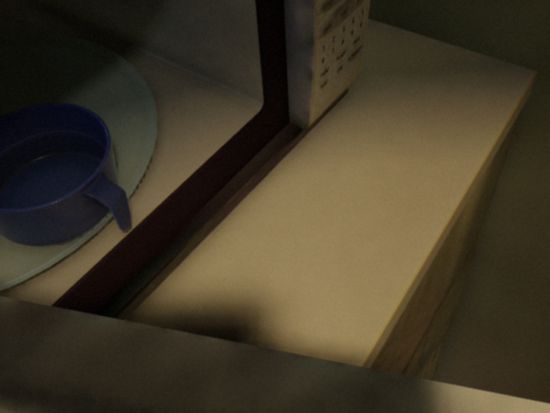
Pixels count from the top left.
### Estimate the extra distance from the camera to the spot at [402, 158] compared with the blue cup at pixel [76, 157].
The gap is 110 millimeters.

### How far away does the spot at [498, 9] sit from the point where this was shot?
Maybe 631 millimeters.

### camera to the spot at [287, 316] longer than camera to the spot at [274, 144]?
nope

